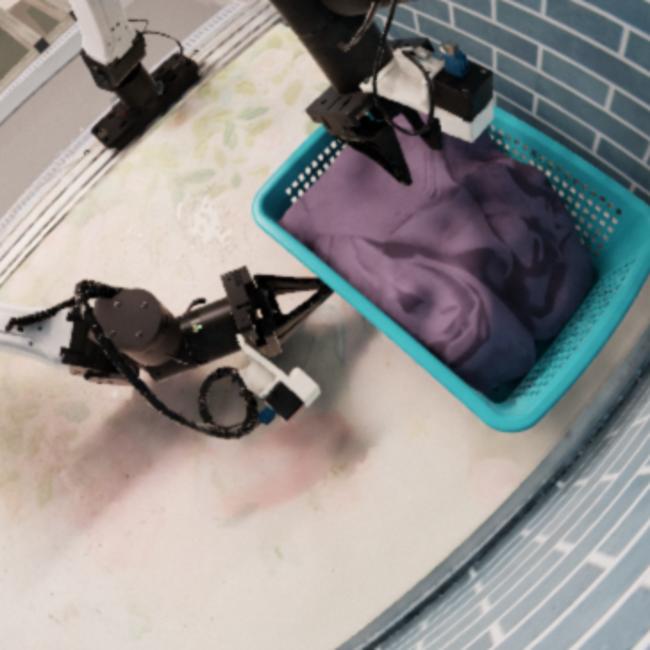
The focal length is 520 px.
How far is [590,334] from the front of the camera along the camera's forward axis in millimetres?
408

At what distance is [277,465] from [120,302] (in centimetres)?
23.5

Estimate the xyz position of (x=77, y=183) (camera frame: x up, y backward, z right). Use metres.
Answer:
(0.230, -0.746, -0.391)

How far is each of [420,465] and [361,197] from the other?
0.268 m

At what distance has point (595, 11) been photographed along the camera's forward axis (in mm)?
388

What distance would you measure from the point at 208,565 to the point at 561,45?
66.7cm

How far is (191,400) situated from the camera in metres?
0.578

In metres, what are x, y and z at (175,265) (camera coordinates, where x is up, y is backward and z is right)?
(0.077, -0.644, -0.190)

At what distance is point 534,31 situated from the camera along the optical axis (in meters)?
0.471

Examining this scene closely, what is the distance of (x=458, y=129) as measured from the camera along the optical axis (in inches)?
12.94

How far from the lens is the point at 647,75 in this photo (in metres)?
0.401

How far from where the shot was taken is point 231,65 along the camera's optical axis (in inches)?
29.52

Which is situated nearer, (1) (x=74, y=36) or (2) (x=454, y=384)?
(2) (x=454, y=384)

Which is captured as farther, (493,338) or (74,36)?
(74,36)

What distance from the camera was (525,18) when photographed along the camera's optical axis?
18.30 inches

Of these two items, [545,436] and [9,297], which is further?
[9,297]

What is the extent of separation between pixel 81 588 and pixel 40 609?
8.1cm
